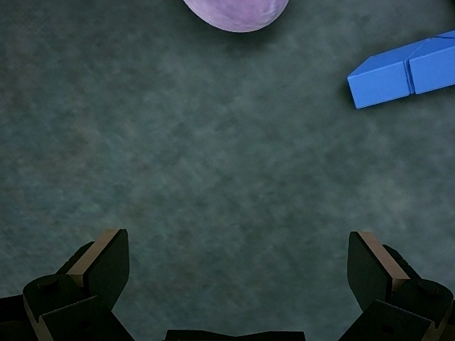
What's the planar correction from the current tool axis to the spot at column 399, row 76 in centimetres? Just the number. Positive means right and up.
=> 9.1, 6.8
what in-plane offset gets the end effector aligned with the spot at column 452, row 50 in the wrist cam view
Use centimetres. Just the number. Positive means right and up.
=> 11.3, 8.2
If the gripper moves 10 centimeters in the direction it points, is it still short of the spot at column 399, row 76, or not? (Y/N)
=> N
Distance from the jaw tips to the spot at column 452, row 50 along the approach axis in centimetres? Just the number.
=> 6.5
